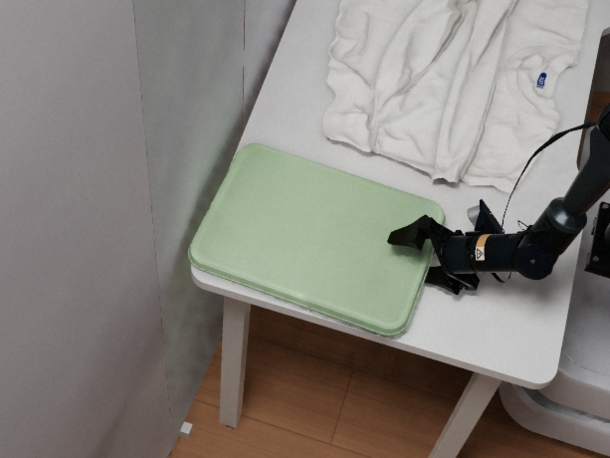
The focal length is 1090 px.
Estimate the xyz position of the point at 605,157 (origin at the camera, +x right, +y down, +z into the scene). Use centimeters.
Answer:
(38.6, -9.2, 140.5)

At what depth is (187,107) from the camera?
1520mm

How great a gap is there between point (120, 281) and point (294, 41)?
2.242 ft

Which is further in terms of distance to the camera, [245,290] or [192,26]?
[245,290]

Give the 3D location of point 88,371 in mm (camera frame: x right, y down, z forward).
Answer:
(-312, 205, 1567)

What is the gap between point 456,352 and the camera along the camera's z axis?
170.0 centimetres

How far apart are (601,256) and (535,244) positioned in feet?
0.840

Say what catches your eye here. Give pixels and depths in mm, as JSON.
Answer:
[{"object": "green tray", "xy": [265, 196], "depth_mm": 1791}, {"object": "white garment", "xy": [432, 89], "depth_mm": 1951}]

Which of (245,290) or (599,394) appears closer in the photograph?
(245,290)

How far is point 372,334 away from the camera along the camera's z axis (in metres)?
1.705

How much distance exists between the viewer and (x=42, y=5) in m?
0.956

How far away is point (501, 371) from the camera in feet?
5.543

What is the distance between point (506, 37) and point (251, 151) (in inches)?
21.87

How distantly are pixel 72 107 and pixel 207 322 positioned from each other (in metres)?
1.181

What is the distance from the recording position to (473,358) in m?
1.697

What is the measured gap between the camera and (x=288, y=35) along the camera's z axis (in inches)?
78.67

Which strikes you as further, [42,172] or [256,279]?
[256,279]

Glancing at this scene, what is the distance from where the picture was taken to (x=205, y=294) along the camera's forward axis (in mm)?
2127
